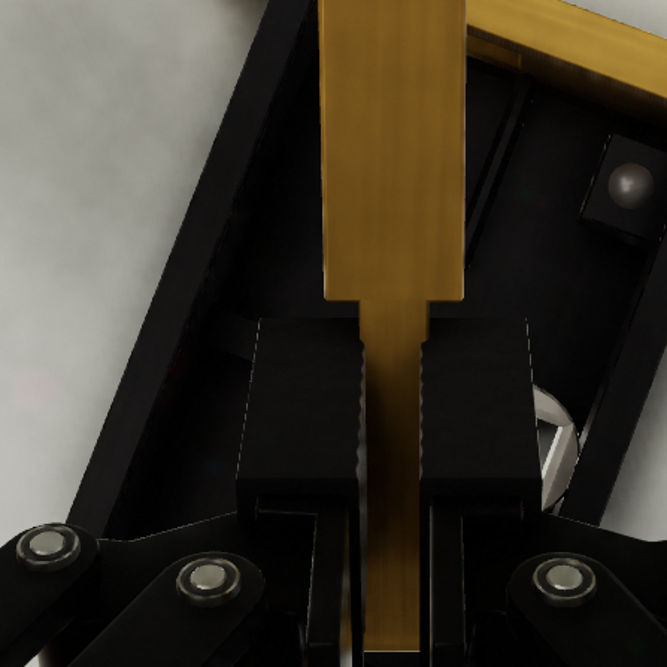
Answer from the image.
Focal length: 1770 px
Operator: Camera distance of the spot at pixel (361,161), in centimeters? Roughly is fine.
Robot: Roughly 12cm.
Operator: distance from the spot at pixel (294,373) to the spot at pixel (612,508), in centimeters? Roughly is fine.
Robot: My estimate is 9cm.
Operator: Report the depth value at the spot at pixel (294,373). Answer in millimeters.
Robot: Roughly 124mm from the viewpoint.
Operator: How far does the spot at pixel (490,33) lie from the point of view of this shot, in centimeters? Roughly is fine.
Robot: 18cm, roughly.
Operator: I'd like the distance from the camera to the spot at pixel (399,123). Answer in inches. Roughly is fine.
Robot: The depth is 5in.
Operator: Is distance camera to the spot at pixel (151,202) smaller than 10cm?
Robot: no
